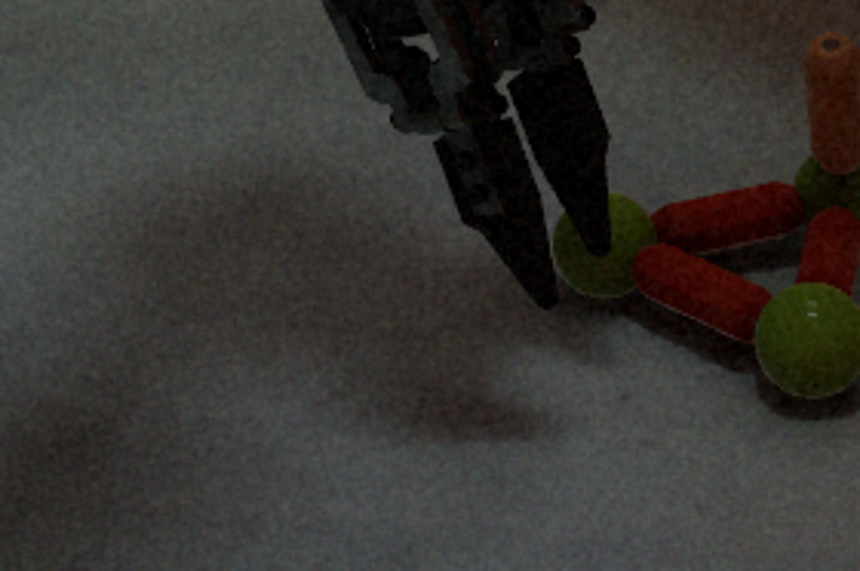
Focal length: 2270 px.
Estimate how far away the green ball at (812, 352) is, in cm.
66.5
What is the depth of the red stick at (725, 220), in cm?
75.7
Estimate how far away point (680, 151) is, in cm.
82.0
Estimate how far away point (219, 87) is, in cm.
87.7
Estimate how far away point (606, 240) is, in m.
0.680
